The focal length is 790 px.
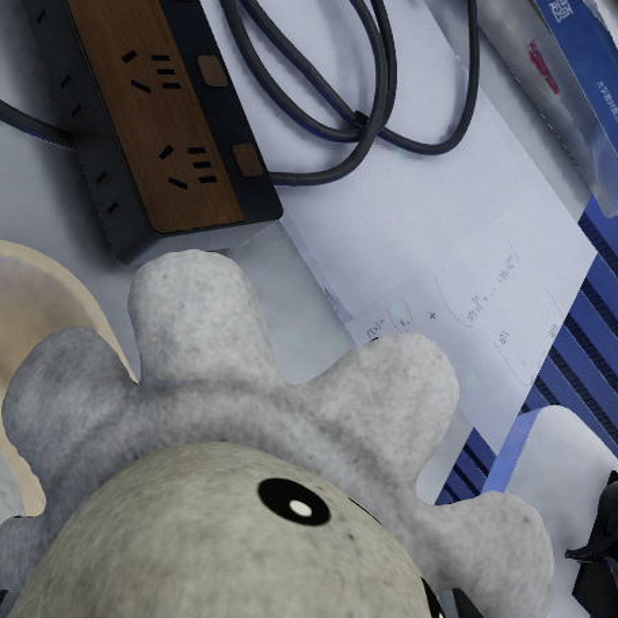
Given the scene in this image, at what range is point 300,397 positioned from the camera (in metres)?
0.111

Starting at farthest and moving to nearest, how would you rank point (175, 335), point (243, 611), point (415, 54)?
point (415, 54)
point (175, 335)
point (243, 611)

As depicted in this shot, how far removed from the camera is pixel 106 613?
2.95 inches

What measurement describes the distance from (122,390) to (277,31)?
327 mm

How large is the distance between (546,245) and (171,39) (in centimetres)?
29.8

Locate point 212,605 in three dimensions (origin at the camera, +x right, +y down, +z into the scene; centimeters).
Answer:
(-0.9, 2.7, 7.3)

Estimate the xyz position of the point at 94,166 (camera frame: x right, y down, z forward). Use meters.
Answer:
(-0.083, -0.055, 0.305)

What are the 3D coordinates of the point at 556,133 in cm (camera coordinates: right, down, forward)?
(18.2, -12.9, 58.0)

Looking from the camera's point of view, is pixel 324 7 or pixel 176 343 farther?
pixel 324 7

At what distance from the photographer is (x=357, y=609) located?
0.251ft

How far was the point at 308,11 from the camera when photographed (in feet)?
1.444

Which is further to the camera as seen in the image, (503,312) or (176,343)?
(503,312)

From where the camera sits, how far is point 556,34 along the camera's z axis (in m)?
0.535

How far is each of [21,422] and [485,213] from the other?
0.408m

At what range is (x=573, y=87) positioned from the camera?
0.594 metres

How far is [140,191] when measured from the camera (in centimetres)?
29.0

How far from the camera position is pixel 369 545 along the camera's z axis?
0.084m

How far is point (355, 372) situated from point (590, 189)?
20.84 inches

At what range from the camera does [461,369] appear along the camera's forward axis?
42.6 cm

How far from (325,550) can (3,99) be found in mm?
282

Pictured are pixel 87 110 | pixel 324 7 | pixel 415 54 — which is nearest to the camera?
pixel 87 110
